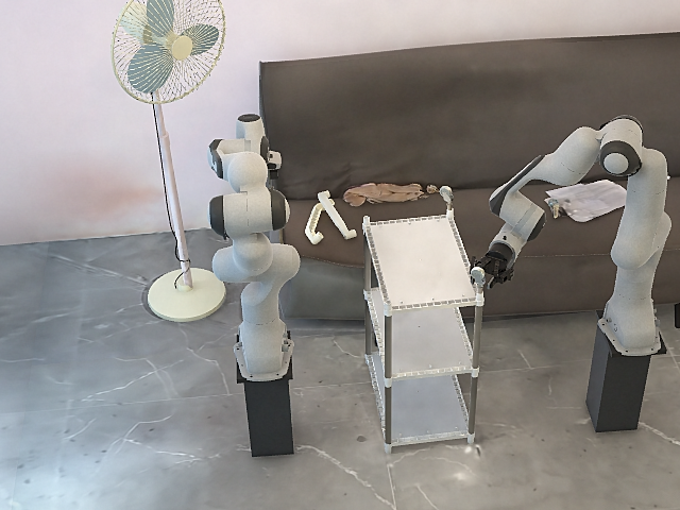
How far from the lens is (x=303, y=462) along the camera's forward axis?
3.761 meters

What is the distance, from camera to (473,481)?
3.679 m

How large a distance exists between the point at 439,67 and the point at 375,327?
1081 mm

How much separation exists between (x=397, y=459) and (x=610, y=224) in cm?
119.9

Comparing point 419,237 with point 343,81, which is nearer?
point 419,237

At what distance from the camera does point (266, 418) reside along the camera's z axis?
3675 mm

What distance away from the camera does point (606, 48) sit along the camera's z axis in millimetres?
4276

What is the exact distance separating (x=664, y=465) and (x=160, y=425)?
1.679 metres

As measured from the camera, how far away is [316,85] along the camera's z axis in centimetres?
419.5

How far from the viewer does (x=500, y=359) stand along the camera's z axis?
412.0 centimetres

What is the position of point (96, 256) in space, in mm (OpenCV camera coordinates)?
(-993, 6, 4657)

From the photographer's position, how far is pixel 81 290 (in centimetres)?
448.9

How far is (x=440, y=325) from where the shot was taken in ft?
12.324

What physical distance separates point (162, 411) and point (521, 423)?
123.3 centimetres

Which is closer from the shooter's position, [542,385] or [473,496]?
[473,496]

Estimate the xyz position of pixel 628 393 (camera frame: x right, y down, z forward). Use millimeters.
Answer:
(939, 451, 3724)
